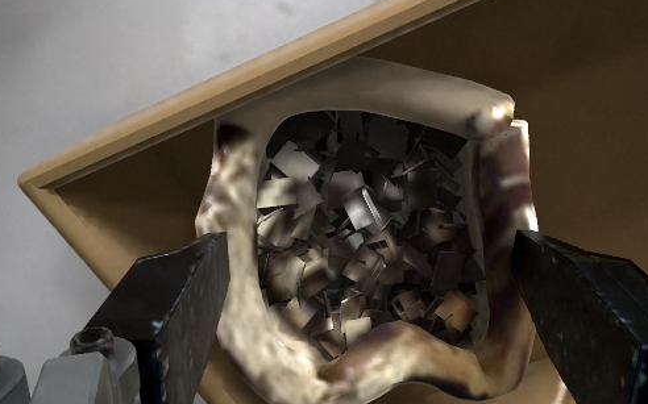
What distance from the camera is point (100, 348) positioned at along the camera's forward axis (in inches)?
2.69

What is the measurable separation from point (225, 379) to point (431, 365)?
0.166ft

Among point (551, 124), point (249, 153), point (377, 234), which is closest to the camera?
point (249, 153)

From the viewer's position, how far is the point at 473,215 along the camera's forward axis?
0.483 feet

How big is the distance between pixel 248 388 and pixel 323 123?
72 mm

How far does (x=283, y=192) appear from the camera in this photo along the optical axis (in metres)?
0.14

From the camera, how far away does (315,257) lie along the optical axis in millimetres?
151

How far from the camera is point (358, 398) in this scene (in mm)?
136

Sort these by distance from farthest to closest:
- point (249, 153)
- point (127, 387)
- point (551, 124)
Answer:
point (551, 124)
point (249, 153)
point (127, 387)

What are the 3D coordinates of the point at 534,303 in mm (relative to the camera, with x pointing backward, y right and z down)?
(-113, 43, 21)

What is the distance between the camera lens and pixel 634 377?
0.253 ft

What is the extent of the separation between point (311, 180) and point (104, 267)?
0.05 metres

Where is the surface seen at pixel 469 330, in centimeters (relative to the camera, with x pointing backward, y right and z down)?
(-15.2, 4.0, 3.5)

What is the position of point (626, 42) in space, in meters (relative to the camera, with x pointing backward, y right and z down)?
(-0.159, 0.087, -0.046)

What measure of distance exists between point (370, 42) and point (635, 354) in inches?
2.68

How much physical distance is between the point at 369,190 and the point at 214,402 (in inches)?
2.55

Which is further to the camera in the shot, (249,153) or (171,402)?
(249,153)

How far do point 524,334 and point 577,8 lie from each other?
9.3cm

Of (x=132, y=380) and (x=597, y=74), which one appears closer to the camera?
(x=132, y=380)

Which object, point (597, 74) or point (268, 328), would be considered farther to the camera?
point (597, 74)

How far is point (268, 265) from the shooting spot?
0.14m

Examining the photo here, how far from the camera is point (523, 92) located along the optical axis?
164 mm

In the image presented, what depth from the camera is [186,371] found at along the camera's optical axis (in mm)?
90
